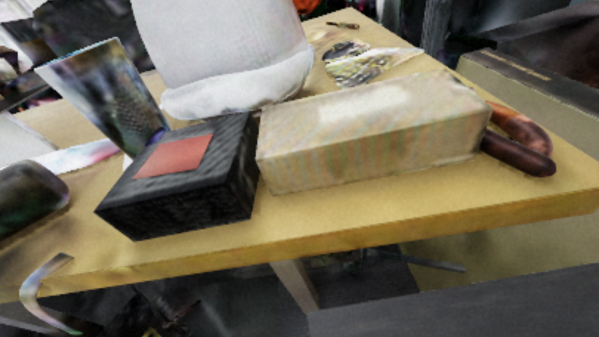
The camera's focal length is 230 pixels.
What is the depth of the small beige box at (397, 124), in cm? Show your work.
Actual size ≈ 15.9 cm
Edges: (256, 150), (493, 108)
Apparent size = √((493 − 256)² + (150 − 108)²) = 241 px
Distance = focal length × actual size / apparent size = 230 × 15.9 / 241 = 15.2 cm
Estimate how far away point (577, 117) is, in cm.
30.5
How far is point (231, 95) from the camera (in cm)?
21.6
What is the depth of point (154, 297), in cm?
105.7
